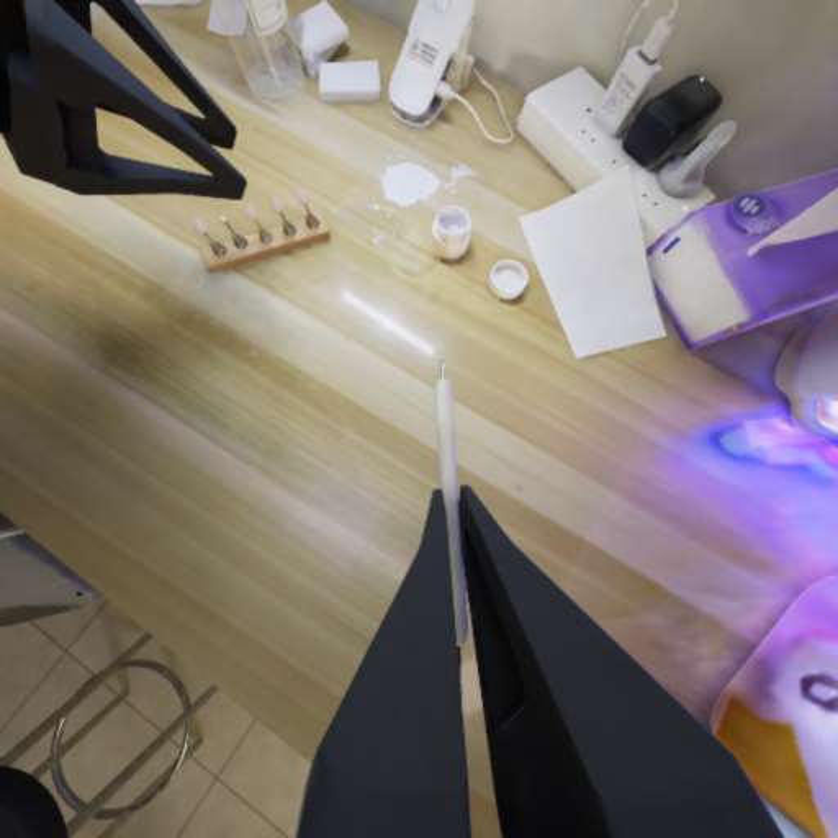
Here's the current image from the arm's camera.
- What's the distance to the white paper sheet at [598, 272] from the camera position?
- around 24.4 cm
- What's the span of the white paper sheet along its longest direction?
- around 15.0 cm
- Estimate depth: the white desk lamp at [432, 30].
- around 23.9 cm
